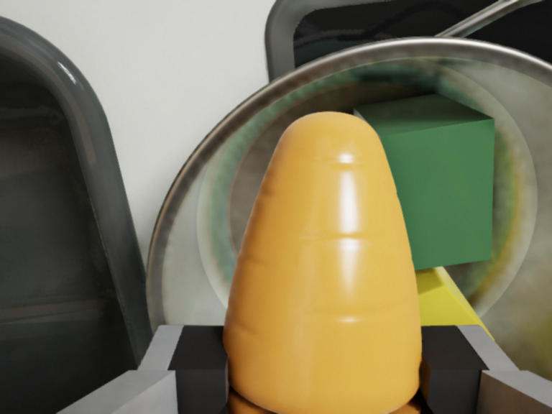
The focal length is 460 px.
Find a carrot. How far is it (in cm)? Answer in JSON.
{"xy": [336, 273], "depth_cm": 6.9}
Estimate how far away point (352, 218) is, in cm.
7.0
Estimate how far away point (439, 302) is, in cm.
12.1
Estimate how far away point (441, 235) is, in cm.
11.7
